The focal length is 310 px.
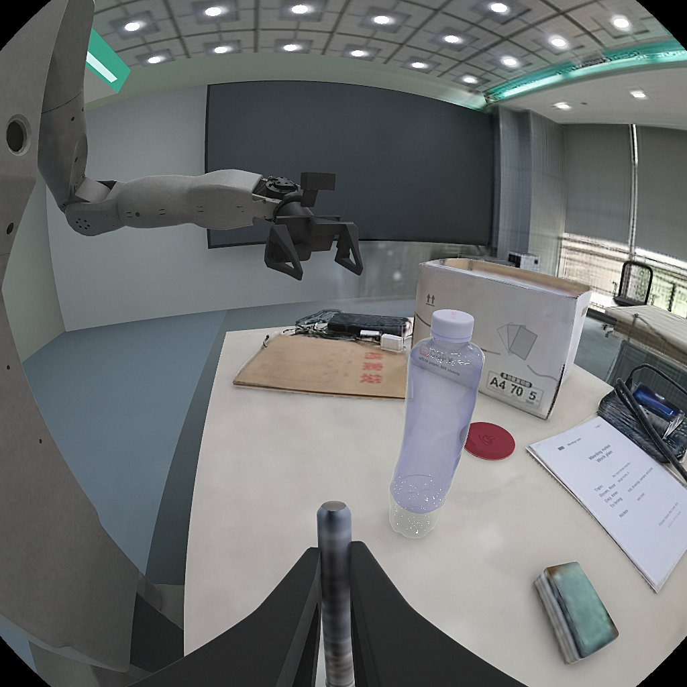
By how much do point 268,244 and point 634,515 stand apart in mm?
624

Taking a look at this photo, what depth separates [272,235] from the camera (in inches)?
15.15

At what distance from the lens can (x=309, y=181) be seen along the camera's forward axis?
369 millimetres

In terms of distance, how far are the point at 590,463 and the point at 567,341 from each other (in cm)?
19.4

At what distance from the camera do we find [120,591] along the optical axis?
21.9cm

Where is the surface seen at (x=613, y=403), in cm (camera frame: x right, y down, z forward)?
(53.1, 11.8, 44.1)

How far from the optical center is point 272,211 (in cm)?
48.1

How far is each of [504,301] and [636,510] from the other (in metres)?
0.382

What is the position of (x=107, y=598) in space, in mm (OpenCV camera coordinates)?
(-263, 283, 188)

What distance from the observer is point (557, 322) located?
15.70 inches

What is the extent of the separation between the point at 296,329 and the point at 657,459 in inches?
35.16

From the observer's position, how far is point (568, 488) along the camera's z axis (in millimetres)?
305

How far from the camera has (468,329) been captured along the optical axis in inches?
7.90

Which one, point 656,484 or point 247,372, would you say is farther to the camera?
point 247,372

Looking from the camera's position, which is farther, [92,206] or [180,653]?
[92,206]

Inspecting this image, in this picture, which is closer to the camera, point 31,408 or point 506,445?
point 31,408

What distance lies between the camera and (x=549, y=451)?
0.377 meters
